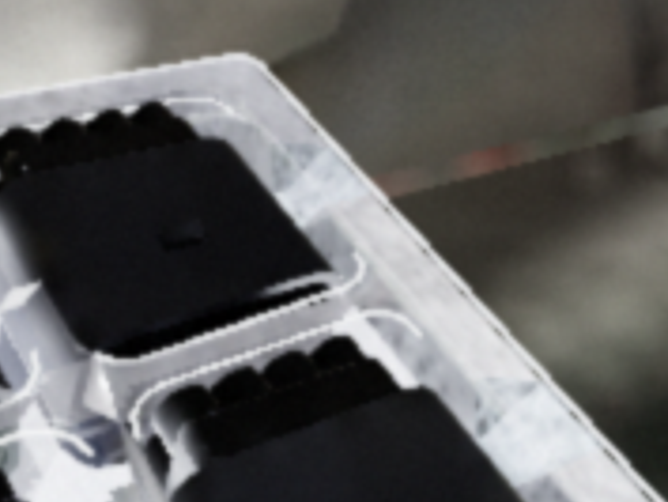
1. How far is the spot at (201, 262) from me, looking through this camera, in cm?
19.8
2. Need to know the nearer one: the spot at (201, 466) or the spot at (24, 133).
spot at (201, 466)
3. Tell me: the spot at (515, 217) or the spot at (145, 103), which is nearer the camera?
spot at (145, 103)
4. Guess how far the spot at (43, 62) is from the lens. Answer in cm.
27.4
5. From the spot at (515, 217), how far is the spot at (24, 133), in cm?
19.6
